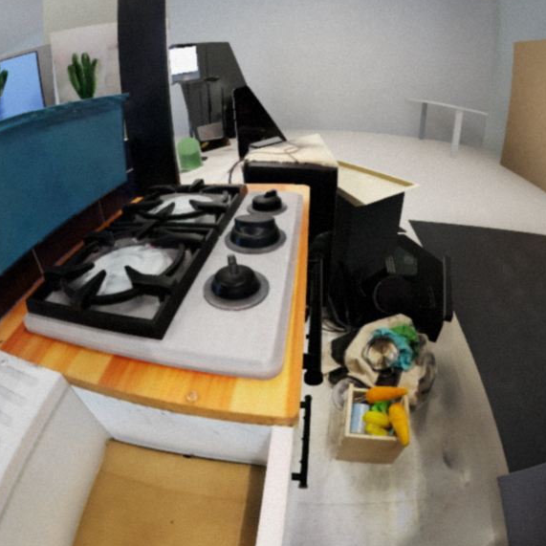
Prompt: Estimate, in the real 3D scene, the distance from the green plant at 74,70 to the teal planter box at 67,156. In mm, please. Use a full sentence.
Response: The 3D distance between the green plant at 74,70 and the teal planter box at 67,156 comes to 128 mm.

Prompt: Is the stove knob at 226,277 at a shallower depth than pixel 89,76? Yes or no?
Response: Yes

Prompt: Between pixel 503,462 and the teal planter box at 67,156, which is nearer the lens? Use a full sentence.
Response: In this photo, of the teal planter box at 67,156 and pixel 503,462, the one closer to the camera is the teal planter box at 67,156.

